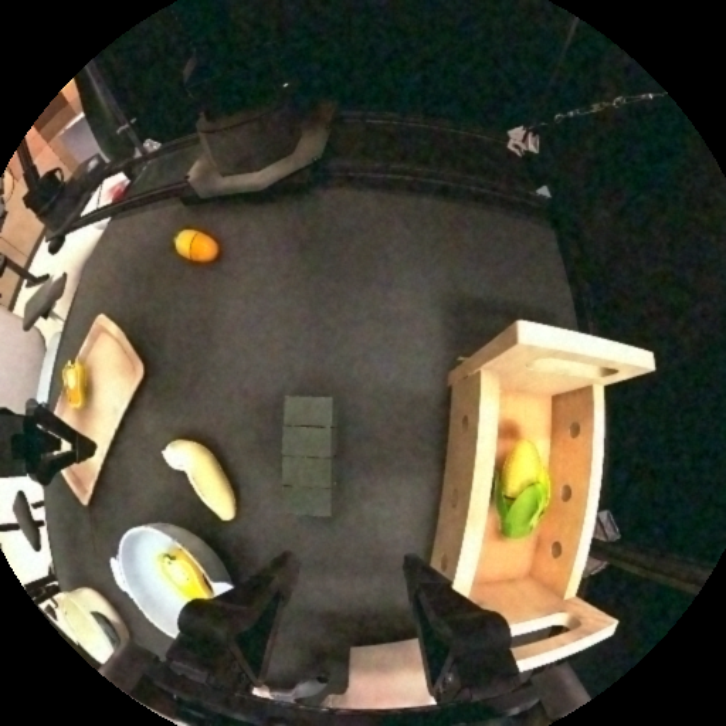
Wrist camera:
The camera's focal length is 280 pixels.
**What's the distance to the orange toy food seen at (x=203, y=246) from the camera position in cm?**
24.9 cm

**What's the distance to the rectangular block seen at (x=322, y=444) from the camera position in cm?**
19.3 cm

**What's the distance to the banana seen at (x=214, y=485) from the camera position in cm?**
19.1 cm

